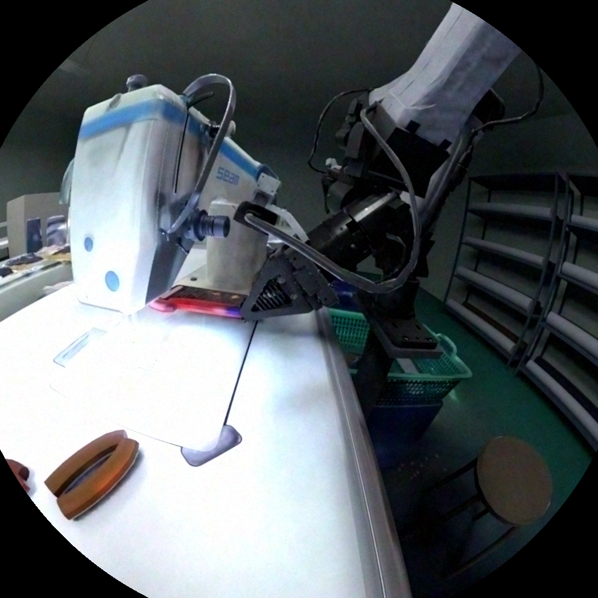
Prompt: What distance separates the green plastic basket at (430, 378) from the camera? Tell me briefly.
Response: Somewhere near 54.0cm.

Prompt: What distance separates the surface at (420, 410) from the camera? Tell me briefly.
Response: Somewhere near 62.8cm.

Prompt: What distance separates the surface at (199, 165) from the camera? Tell me briefly.
Response: Somewhere near 15.4cm.

Prompt: What distance separates the surface at (392, 242) from the camera? Tell me briefly.
Response: Somewhere near 30.6cm.

